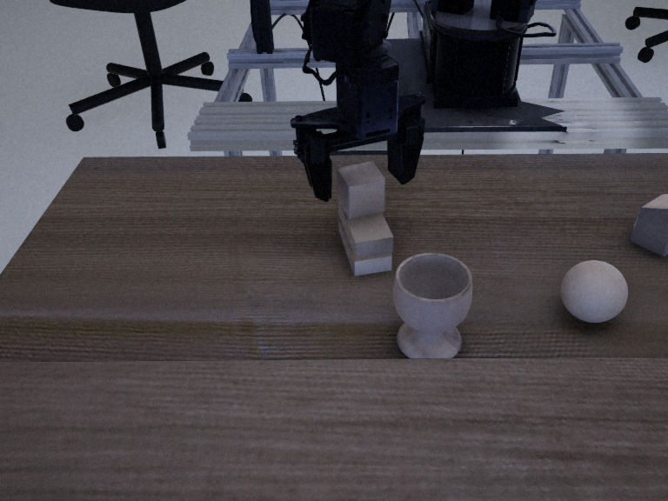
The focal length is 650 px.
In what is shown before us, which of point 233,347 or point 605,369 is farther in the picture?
point 233,347

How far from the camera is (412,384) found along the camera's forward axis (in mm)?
240

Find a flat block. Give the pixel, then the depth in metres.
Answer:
(378, 265), 0.493 metres

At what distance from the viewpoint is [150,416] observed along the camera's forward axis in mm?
233

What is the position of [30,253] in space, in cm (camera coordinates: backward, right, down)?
(-53.6, -24.8, 0.2)

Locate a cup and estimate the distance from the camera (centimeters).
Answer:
(428, 289), 43.1 centimeters

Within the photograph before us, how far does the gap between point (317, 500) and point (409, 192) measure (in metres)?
0.41

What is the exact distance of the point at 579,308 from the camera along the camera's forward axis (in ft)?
1.41

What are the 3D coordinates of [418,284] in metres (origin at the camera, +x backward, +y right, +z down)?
(-0.430, 0.056, 0.023)

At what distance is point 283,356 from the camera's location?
0.43 metres

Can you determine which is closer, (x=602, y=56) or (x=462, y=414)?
(x=462, y=414)

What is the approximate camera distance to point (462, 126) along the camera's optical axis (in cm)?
65.5

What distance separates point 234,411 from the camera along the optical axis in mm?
233

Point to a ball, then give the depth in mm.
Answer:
(591, 293), 423 mm

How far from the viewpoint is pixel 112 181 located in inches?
24.41

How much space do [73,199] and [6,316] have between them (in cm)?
15.3

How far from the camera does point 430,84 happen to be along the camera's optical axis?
2.391 ft

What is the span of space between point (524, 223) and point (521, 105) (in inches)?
7.74

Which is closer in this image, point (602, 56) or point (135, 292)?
point (135, 292)

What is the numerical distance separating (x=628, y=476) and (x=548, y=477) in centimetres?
2.5
